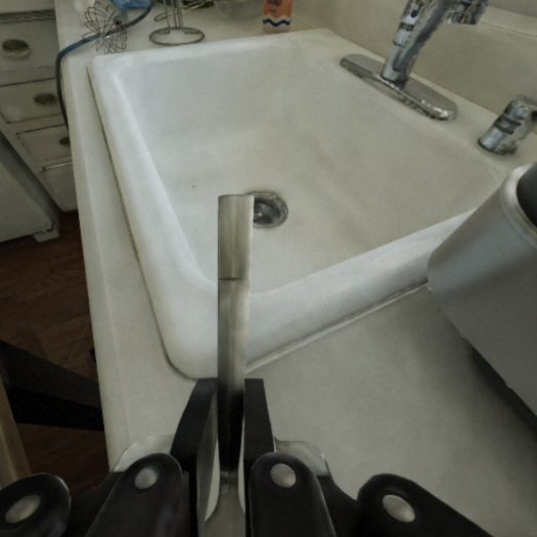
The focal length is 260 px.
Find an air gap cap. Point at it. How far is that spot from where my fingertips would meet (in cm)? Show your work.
Where the fingertips would meet: at (231, 405), depth ≈ 9.4 cm
Air gap cap: at (519, 107), depth ≈ 30.3 cm
Forward = object depth − fingertip depth = 30.3 − 9.4 = 20.9 cm
Right of the fingertips ≈ 32.3 cm
Down from the fingertips ≈ -23.0 cm
Distance = √(forward² + right² + down²) = √(20.9² + 32.3² + (-23.0)²) = 44.8 cm
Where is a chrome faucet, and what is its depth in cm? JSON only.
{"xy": [459, 1], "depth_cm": 20.9}
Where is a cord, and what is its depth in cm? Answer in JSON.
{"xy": [57, 82], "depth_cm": 54.0}
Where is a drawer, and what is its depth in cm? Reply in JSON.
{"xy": [7, 47], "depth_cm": 89.3}
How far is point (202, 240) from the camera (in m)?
0.492
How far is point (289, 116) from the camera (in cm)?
67.3
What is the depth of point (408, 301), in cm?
22.2
